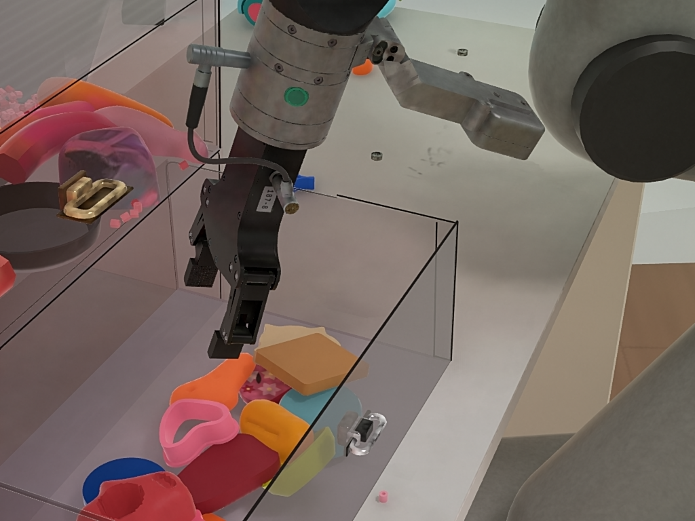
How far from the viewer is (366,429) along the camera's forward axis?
27.85 inches

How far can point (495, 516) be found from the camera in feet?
4.154

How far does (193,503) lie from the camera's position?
2.269 feet

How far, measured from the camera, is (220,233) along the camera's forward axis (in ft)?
2.451

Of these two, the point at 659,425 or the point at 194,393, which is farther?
the point at 659,425

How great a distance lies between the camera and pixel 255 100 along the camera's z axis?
675mm

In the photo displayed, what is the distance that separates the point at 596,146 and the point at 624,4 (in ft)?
0.310

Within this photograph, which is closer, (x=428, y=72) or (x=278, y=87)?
(x=278, y=87)

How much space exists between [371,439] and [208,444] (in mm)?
121

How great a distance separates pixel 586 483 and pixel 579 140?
344mm

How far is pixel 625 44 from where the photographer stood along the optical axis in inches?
32.50

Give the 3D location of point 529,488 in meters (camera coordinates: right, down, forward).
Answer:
(0.164, 0.205, 1.143)

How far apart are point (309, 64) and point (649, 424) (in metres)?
0.536

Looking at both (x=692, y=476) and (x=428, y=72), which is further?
(x=692, y=476)

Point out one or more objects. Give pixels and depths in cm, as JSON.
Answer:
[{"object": "pink cookie cutter", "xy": [177, 452], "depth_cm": 76.3}]

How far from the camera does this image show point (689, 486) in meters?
1.028

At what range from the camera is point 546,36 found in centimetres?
87.1

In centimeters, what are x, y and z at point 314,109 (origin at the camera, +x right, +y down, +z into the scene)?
(-1.7, -8.0, 67.4)
